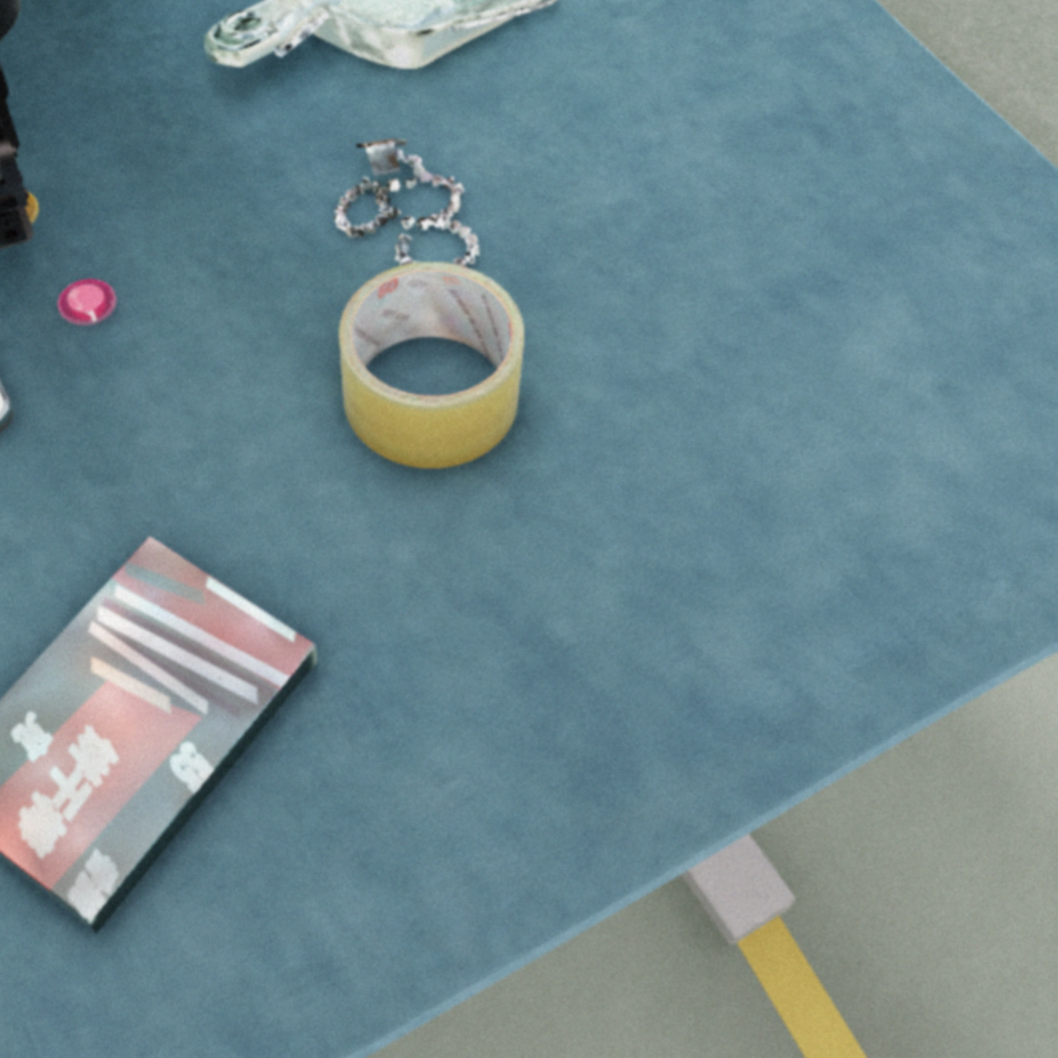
Question: Could a parallel gripper set to 17 centimetres close around the yellow tape roll at (379,310)? (Y/N)
Answer: Y

Question: Distance between the yellow tape roll at (379,310) and the pink whiteboard magnet at (80,306) please
Answer: around 16.3 centimetres

Question: Quick one: depth of the pink whiteboard magnet at (80,306)?
Answer: around 76.3 centimetres

